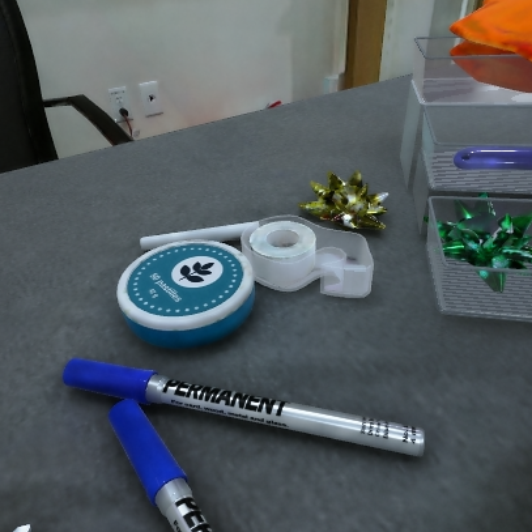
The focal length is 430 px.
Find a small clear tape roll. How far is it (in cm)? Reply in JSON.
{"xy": [294, 247], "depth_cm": 26.5}
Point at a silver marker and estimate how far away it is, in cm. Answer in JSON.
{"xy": [357, 432], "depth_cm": 17.5}
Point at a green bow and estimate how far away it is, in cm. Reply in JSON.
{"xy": [511, 255], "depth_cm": 23.7}
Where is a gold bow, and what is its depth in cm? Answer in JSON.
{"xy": [339, 207], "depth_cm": 31.9}
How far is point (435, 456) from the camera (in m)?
0.18
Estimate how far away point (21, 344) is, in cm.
24.1
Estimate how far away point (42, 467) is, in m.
0.18
